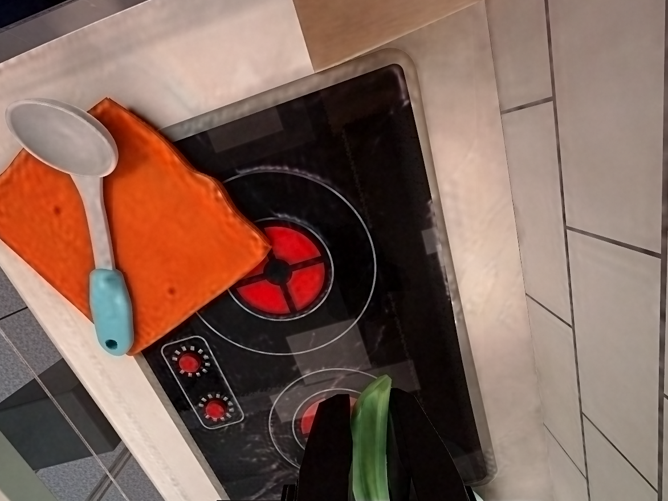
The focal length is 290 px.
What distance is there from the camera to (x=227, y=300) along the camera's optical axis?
6.49 inches

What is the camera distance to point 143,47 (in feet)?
0.43

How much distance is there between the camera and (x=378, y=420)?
0.378 feet

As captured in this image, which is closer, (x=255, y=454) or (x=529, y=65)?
(x=529, y=65)

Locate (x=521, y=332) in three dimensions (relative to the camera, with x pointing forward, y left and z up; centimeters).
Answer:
(17.2, -11.2, -4.8)

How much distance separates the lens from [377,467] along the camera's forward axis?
0.401 ft

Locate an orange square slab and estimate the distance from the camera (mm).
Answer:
(191, 223), 144 mm

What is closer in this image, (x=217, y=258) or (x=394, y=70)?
(x=394, y=70)

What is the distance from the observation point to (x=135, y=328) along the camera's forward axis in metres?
0.16

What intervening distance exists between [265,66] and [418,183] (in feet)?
0.29

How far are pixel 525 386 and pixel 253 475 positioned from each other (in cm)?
19.2

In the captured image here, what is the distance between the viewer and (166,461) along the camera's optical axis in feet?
0.69

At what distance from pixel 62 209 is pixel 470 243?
207 millimetres

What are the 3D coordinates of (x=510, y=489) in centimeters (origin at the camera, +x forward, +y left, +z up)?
(21.2, -12.9, -17.4)

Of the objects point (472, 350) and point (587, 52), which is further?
point (472, 350)

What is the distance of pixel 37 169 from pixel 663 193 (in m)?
0.24

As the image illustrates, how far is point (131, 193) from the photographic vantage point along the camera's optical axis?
0.14m

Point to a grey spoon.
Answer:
(37, 123)

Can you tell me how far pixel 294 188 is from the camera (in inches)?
5.71
